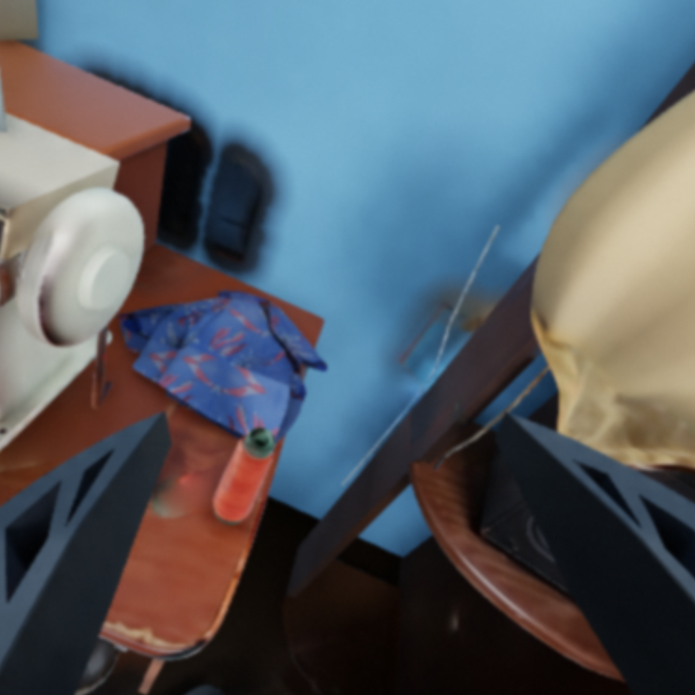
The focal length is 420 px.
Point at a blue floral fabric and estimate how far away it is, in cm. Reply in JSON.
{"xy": [245, 382], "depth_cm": 48.7}
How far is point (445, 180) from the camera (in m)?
0.573
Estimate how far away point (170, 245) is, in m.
0.765
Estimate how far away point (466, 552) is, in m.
0.503
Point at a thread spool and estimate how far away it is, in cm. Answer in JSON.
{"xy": [241, 499], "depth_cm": 34.4}
